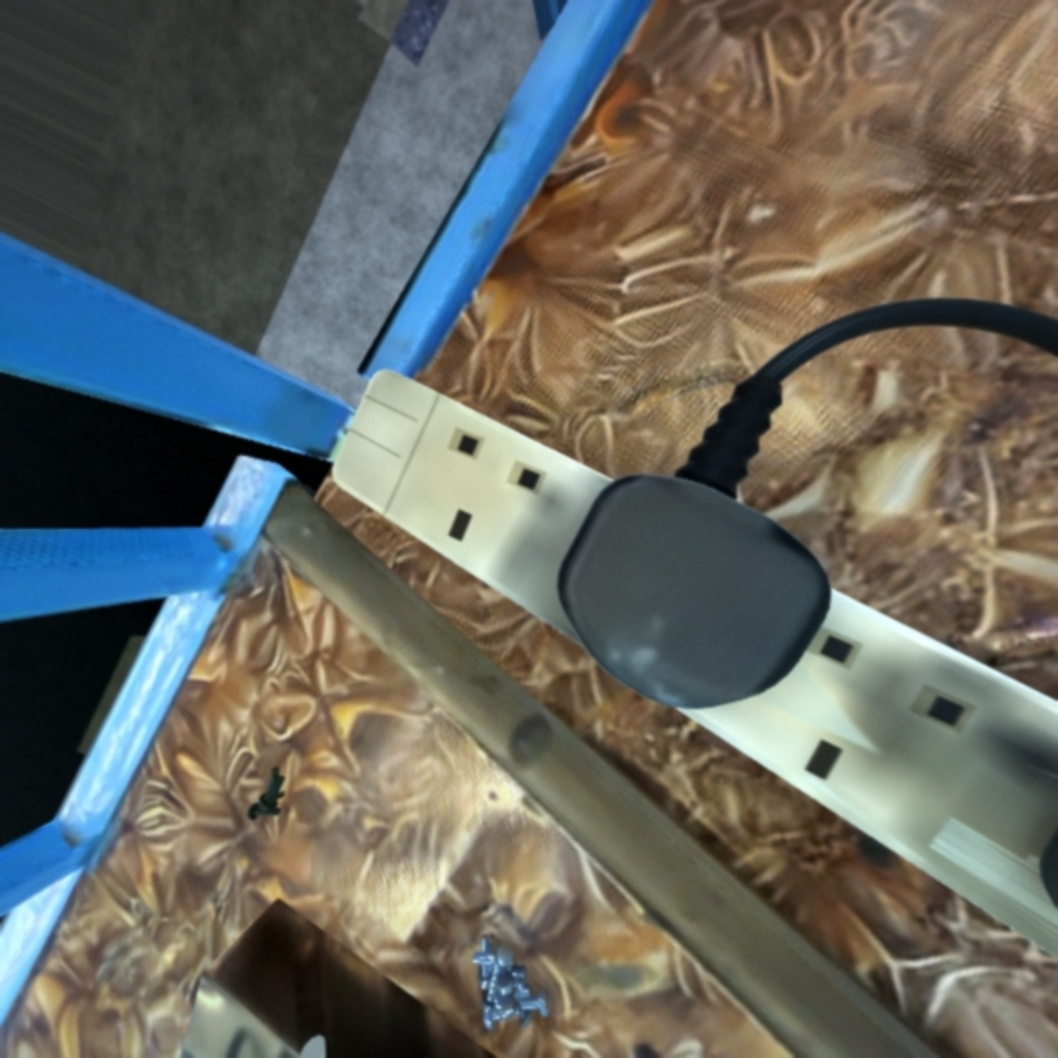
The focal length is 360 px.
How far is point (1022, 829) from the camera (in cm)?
7.6
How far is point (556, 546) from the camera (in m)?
0.105
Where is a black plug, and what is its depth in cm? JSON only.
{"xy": [738, 612], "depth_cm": 7.1}
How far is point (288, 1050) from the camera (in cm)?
12.1
